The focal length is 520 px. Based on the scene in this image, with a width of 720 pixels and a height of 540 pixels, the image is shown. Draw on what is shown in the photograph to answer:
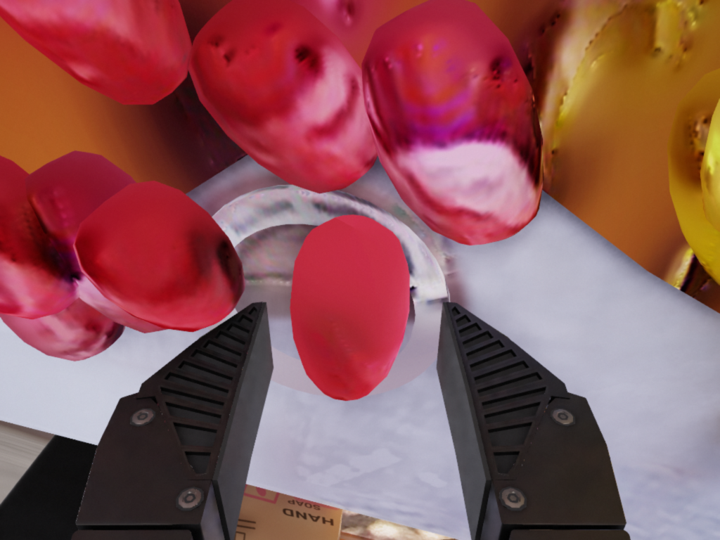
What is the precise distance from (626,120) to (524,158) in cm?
2.9

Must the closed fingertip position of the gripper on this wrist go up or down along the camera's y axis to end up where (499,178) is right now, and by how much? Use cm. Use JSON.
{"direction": "up", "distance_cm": 4.2}

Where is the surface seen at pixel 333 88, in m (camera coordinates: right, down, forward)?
(-0.006, -0.043, 0.123)

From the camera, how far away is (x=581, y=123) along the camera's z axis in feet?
0.432

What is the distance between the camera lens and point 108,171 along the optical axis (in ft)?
0.514

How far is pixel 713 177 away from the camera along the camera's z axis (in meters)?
0.104

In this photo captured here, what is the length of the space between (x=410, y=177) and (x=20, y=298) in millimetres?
117

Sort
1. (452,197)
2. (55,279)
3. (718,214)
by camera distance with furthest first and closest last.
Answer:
(55,279)
(452,197)
(718,214)

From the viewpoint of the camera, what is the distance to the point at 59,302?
0.157m

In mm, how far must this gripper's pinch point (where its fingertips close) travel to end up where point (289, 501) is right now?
1343

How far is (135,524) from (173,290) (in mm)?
60

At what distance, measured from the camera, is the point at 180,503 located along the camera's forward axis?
102 millimetres

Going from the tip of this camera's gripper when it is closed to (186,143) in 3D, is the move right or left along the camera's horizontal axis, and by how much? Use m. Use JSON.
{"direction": "left", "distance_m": 0.050}

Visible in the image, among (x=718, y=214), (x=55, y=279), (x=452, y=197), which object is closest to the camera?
(x=718, y=214)

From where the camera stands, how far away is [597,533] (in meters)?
0.097

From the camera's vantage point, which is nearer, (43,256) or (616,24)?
(616,24)

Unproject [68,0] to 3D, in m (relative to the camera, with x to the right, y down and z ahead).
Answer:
(-0.062, -0.057, 0.109)

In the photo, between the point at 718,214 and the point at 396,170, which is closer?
the point at 718,214

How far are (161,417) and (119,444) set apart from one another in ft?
0.034

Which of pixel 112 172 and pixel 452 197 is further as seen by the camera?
pixel 112 172

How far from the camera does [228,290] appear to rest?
15.2 cm

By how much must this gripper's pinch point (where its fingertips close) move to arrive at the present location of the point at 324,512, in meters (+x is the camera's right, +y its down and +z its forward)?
(-0.092, 0.623, 1.191)

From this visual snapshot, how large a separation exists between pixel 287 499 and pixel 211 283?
4.498 ft

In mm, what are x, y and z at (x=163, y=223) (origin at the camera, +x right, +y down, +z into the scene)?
(-52, -12, 138)

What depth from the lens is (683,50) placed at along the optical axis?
11.8 centimetres

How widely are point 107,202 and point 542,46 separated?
118mm

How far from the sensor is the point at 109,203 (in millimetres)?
138
